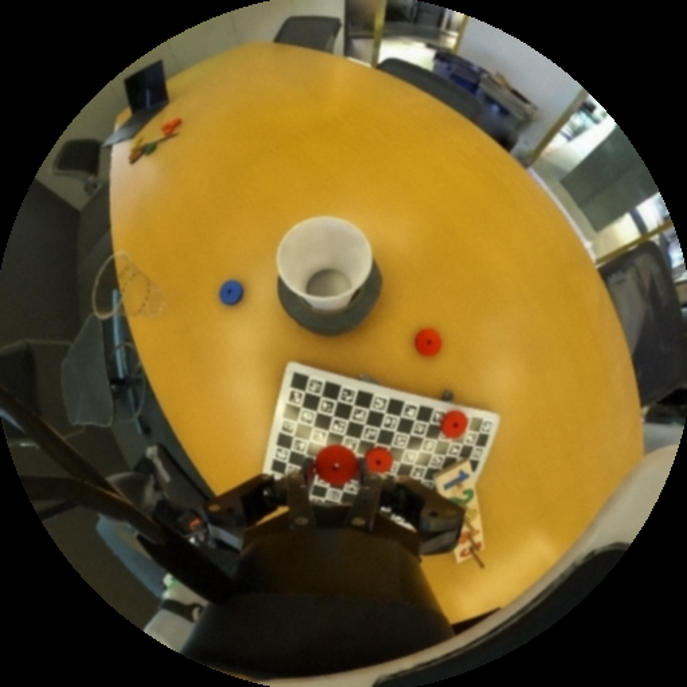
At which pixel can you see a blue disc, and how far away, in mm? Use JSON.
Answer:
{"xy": [232, 287], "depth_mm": 309}

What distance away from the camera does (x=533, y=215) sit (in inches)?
13.73

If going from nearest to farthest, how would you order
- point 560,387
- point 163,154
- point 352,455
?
point 352,455
point 560,387
point 163,154

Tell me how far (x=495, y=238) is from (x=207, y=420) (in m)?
0.55

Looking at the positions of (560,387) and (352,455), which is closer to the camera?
(352,455)

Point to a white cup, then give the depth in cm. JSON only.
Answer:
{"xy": [325, 277], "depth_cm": 31.3}

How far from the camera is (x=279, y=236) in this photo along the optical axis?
33.0 cm

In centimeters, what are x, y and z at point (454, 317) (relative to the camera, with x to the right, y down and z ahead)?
(15.8, -3.7, 31.9)

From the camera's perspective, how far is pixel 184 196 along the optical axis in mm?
343

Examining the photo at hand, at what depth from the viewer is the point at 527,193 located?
1.169 feet

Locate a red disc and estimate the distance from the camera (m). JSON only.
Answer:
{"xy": [345, 463], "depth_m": 0.182}

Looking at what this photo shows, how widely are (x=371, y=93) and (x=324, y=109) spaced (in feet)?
0.54

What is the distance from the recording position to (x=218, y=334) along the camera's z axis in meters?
0.31

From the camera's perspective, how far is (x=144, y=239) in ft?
1.09

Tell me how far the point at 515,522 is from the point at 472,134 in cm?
85.2

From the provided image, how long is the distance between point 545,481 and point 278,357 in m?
0.52

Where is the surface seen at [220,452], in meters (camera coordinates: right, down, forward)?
(-0.176, 0.157, 0.292)

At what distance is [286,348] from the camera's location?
1.021 feet

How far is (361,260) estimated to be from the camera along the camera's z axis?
0.24m
